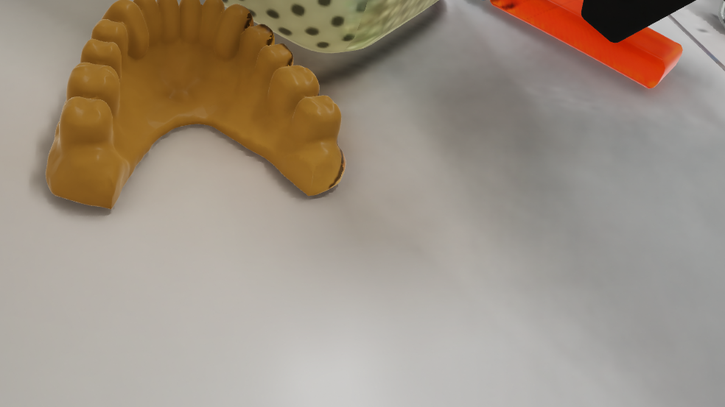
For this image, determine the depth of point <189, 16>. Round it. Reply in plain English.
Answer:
Point <189, 16> has a depth from the camera of 19 cm.
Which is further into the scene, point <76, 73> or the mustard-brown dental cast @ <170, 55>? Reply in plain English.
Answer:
Comparing point <76, 73> with the mustard-brown dental cast @ <170, 55>, the object at greater depth is the mustard-brown dental cast @ <170, 55>.
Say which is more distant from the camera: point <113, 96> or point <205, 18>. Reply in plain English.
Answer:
For point <113, 96> versus point <205, 18>, the deeper object is point <205, 18>.
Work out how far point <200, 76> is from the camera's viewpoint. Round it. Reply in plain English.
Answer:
The camera sees point <200, 76> at a depth of 19 cm.
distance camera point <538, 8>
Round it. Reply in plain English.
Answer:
Point <538, 8> has a depth from the camera of 26 cm.
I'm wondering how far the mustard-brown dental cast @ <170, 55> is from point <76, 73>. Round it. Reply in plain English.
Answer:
The mustard-brown dental cast @ <170, 55> lies at a distance from point <76, 73> of about 3 cm.
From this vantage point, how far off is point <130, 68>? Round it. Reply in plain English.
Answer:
Point <130, 68> lies at roughly 18 cm from the camera.
